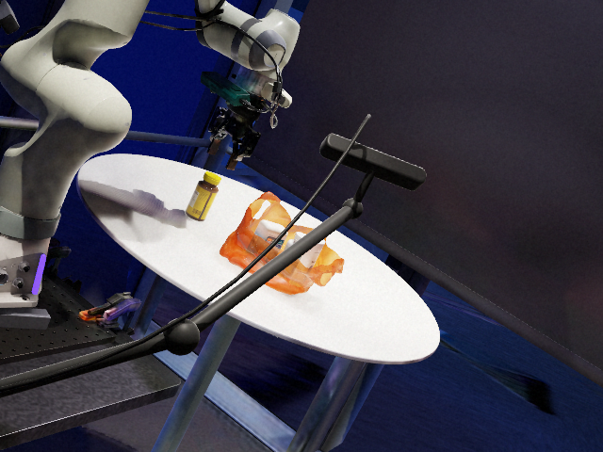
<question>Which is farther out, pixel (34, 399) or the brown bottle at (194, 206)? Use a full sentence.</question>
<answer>Of pixel (34, 399) and the brown bottle at (194, 206), the one with the larger depth is the brown bottle at (194, 206).</answer>
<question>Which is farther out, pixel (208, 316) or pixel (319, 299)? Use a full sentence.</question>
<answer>Of pixel (208, 316) and pixel (319, 299), the one with the larger depth is pixel (319, 299).</answer>
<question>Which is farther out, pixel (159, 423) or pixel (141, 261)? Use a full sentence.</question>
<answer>Of pixel (159, 423) and pixel (141, 261), the one with the larger depth is pixel (159, 423).</answer>
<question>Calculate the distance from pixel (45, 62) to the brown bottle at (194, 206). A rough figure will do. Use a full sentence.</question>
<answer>The distance of pixel (45, 62) from the brown bottle at (194, 206) is about 0.6 m.</answer>
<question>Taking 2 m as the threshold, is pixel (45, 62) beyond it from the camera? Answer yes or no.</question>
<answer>No.</answer>
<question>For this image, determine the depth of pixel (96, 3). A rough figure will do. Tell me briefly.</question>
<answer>From the lens, pixel (96, 3) is about 1.2 m away.</answer>
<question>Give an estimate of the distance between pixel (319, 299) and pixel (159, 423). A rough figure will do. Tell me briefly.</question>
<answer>The distance of pixel (319, 299) from pixel (159, 423) is about 1.5 m.</answer>
